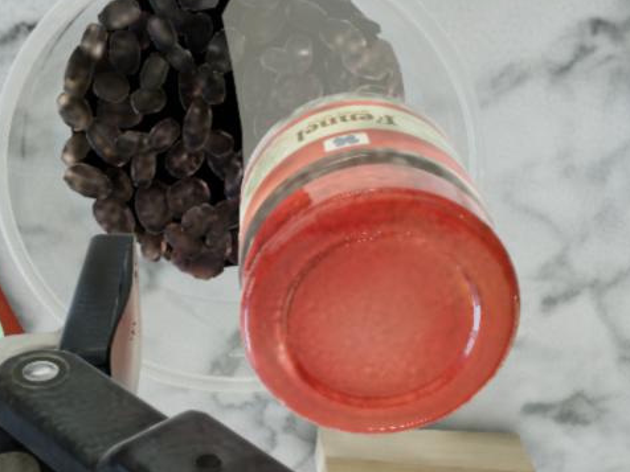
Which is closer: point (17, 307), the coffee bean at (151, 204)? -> The coffee bean at (151, 204)
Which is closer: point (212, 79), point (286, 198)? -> Point (286, 198)
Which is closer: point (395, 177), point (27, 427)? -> Point (27, 427)
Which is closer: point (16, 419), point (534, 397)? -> Point (16, 419)
